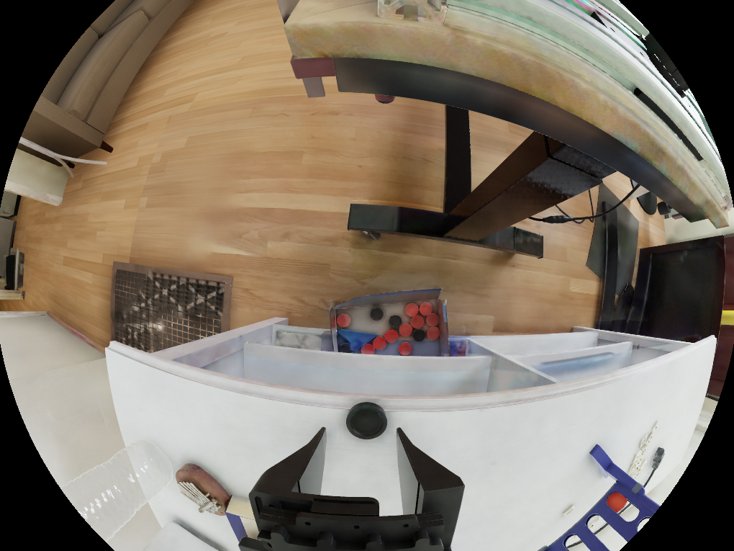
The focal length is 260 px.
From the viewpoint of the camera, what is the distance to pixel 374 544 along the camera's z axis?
0.062 m

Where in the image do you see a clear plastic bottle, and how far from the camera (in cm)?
[155,469], 14.9 cm

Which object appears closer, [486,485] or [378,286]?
[486,485]

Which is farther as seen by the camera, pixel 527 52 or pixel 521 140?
pixel 521 140

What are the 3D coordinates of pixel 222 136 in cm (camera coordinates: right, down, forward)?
(-60.0, -57.8, 84.4)

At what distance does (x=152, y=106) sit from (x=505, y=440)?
1873 mm

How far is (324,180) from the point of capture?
2.714ft

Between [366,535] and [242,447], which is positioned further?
[242,447]

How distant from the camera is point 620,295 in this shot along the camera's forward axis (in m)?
0.780

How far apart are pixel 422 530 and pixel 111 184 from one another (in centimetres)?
173.8

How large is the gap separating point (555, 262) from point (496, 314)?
0.334m

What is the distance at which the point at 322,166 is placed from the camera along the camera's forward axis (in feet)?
2.723

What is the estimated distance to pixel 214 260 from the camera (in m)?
0.816

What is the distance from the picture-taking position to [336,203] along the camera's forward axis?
32.37 inches

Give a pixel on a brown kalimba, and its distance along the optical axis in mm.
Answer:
(216, 503), 159 mm

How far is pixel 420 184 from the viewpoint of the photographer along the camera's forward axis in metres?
0.824

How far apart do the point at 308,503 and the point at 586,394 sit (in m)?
0.276

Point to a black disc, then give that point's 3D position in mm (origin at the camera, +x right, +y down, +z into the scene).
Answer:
(370, 423), at (3, 115, 176)

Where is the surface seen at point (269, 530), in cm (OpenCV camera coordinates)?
(-4.3, 11.2, 6.7)

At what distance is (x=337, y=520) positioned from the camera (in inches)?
2.71
